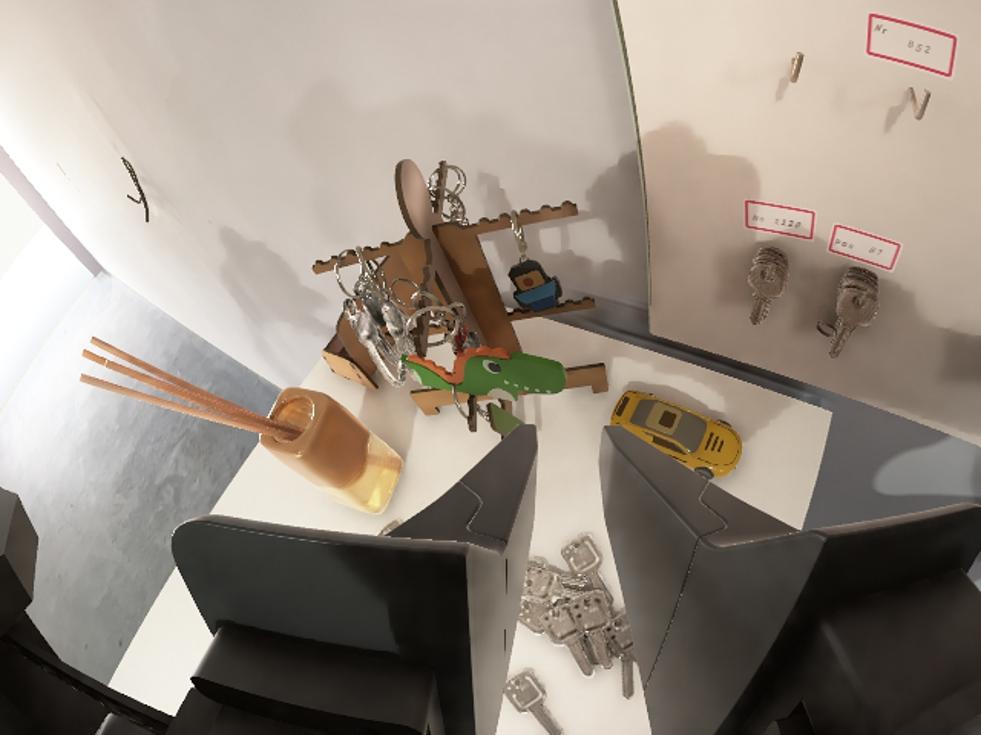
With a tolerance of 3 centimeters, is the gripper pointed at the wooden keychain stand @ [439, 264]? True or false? false
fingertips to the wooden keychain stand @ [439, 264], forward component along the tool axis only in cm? 11.9
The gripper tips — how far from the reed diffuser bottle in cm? 20.5
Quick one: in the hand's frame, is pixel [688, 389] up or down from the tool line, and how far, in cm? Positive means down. 6.7
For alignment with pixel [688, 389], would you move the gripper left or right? right
